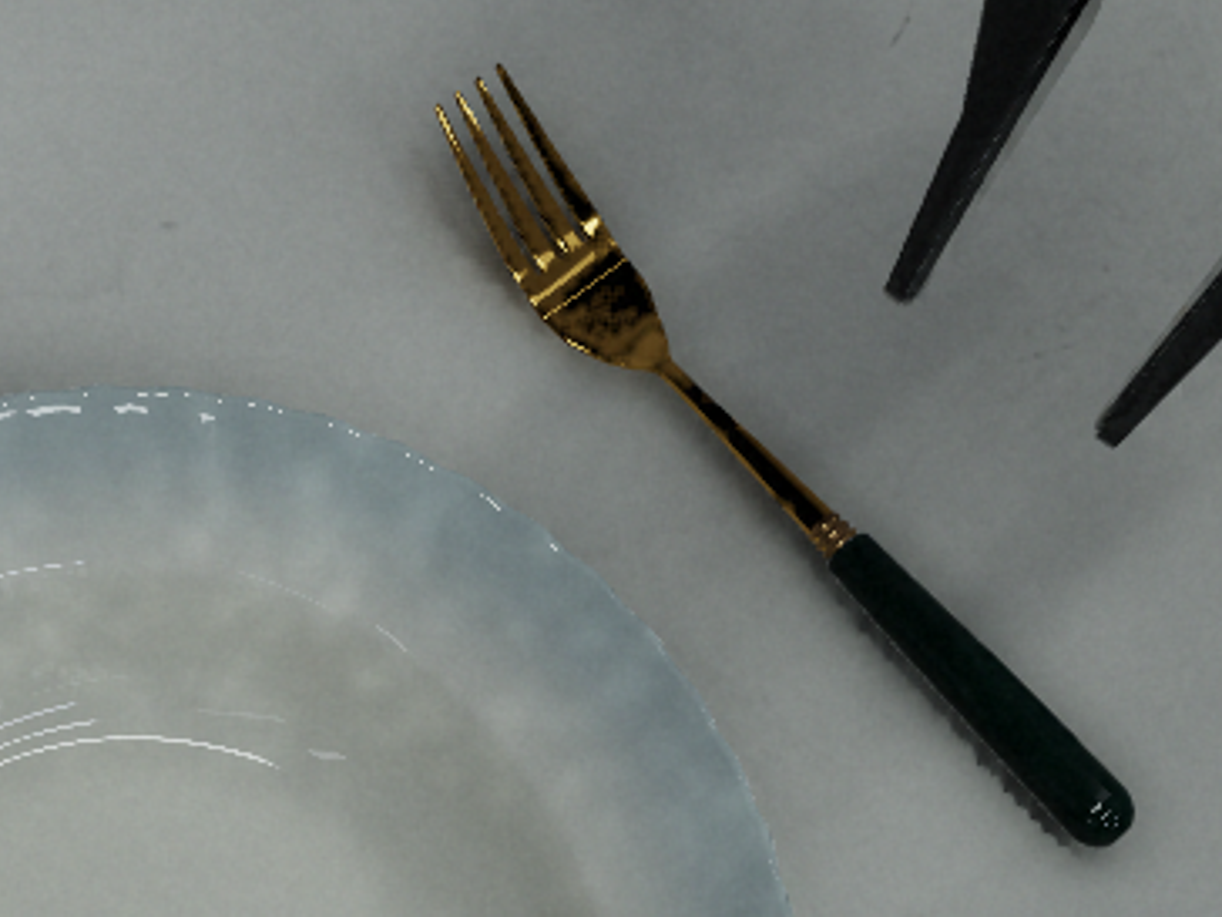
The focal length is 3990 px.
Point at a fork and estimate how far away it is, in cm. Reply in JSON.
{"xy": [592, 320], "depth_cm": 77.5}
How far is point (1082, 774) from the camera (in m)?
0.74
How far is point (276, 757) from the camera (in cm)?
70.3
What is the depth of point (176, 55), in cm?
78.8
